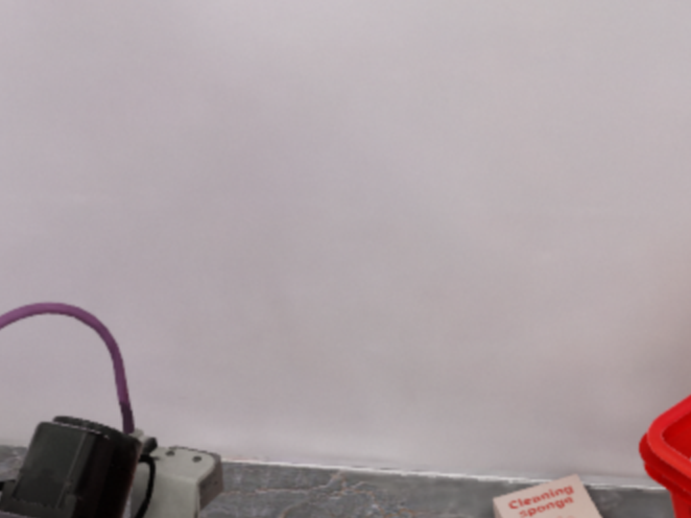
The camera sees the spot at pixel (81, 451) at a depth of 35.6 inches.
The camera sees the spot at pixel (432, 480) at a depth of 48.9 inches.
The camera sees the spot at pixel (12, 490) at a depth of 35.7 inches.
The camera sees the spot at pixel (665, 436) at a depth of 36.0 inches.
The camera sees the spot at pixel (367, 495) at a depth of 48.8 inches.
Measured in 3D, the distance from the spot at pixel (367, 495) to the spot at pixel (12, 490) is 15.7 inches.
